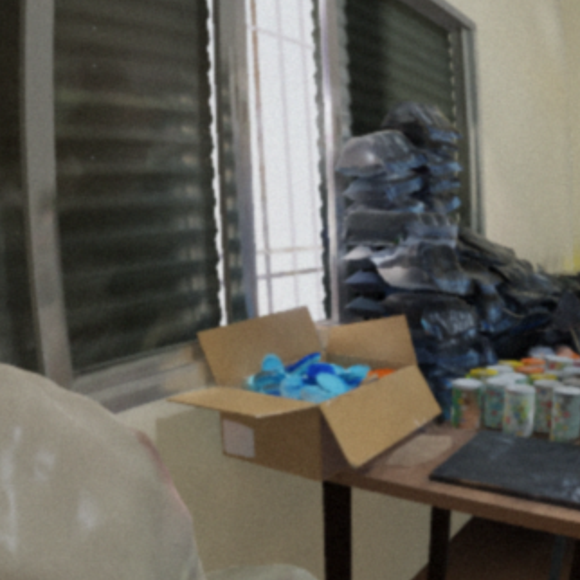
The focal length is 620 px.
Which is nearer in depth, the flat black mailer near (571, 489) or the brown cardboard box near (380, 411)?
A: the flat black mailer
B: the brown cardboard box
A
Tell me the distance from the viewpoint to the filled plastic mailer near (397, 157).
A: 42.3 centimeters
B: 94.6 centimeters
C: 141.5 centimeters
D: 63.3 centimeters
C
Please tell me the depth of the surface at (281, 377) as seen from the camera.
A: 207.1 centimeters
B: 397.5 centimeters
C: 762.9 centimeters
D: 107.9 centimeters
D
